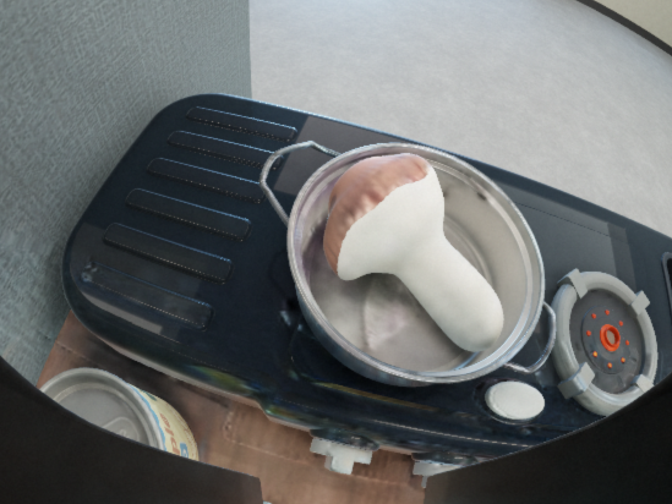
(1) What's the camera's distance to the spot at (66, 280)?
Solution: 0.15 m
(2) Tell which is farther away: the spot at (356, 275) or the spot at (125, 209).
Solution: The spot at (125, 209)
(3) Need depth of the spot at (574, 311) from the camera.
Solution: 0.17 m
